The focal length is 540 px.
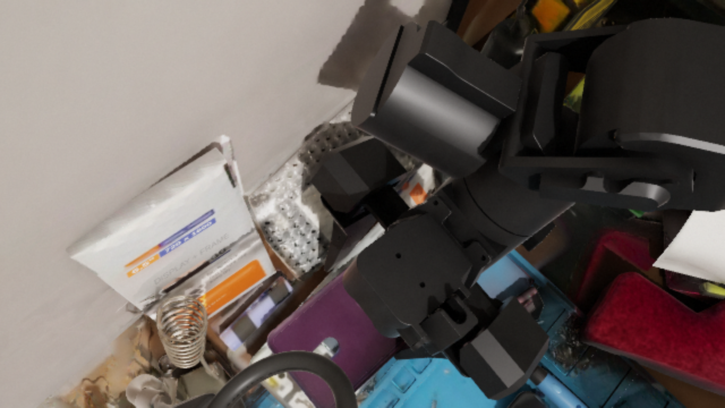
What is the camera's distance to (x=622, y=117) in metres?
0.21

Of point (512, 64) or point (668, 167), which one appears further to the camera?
point (512, 64)

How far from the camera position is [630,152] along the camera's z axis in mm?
215

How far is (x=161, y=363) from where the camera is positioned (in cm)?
35.4

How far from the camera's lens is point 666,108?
0.675 ft

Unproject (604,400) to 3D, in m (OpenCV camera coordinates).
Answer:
(0.194, 0.158, 0.437)

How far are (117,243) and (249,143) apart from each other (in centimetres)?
9.7

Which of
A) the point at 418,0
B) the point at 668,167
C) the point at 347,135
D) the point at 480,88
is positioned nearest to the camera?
the point at 668,167

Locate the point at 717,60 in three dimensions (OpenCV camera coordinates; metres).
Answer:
(0.139, -0.056, 0.214)

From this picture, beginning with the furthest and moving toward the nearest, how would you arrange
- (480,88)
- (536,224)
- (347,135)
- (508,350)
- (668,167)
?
(347,135) → (508,350) → (536,224) → (480,88) → (668,167)

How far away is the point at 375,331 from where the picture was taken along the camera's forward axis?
407 millimetres

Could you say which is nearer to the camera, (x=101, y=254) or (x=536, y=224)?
(x=101, y=254)

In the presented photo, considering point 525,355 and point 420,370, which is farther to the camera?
point 420,370

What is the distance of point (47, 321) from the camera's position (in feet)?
0.97

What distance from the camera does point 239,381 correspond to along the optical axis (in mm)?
246

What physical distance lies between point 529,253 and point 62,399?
38.4cm

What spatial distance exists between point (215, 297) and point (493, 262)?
0.20 m

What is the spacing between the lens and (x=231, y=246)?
350mm

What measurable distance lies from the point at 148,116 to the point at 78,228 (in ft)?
0.22

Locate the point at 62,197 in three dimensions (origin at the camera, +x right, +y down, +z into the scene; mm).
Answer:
(-123, -3, 224)

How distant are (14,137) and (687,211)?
0.48 m

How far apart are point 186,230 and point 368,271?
10.4 centimetres

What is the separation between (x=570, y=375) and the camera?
44.1 centimetres
